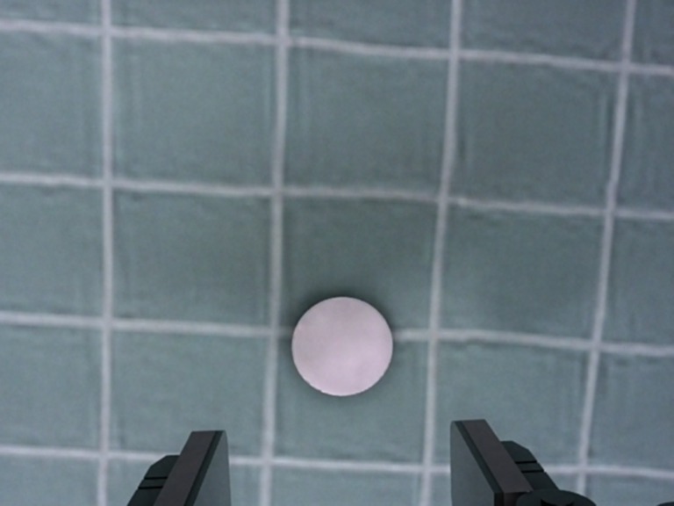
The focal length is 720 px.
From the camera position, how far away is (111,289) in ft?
0.67

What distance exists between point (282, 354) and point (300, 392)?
0.01 m

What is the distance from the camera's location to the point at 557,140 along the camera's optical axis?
20.3 centimetres

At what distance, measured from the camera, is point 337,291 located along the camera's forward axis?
8.13 inches

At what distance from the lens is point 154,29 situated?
196 mm

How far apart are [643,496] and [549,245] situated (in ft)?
0.27

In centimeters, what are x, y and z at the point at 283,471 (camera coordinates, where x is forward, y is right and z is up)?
(21.3, -1.6, -6.5)

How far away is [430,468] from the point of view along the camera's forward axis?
214mm

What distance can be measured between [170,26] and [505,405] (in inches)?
5.66

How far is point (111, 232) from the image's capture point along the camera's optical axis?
0.20 metres

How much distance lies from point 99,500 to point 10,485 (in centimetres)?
2.6

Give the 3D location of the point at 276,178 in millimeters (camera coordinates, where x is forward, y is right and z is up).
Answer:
(202, -17, 21)

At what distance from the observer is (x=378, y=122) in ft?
0.66

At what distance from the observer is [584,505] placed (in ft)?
0.36
